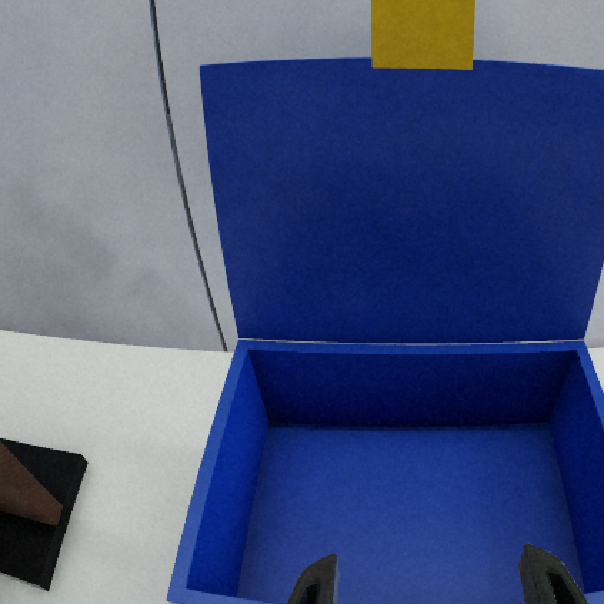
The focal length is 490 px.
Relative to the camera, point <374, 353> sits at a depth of 21 cm.
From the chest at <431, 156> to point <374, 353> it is 9 cm.
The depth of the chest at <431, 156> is 17 cm.
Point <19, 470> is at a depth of 25 cm.
